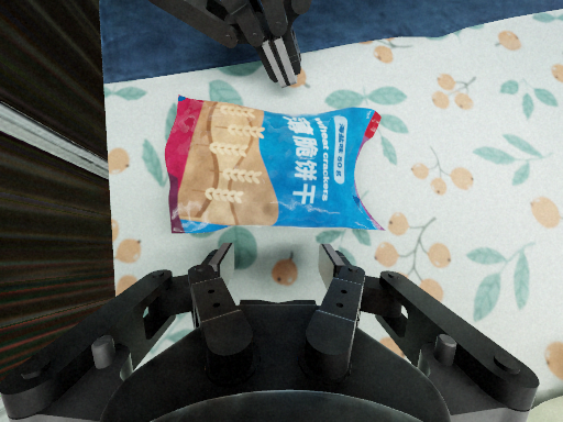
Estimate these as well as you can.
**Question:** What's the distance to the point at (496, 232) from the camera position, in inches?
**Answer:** 7 inches.

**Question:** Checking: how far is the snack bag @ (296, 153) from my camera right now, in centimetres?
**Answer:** 15 centimetres.

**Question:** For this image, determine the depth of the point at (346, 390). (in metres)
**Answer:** 0.05 metres.

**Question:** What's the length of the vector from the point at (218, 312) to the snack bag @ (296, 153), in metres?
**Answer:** 0.12 metres.

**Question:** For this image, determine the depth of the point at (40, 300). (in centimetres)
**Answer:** 46 centimetres.

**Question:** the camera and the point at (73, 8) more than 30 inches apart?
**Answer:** No.

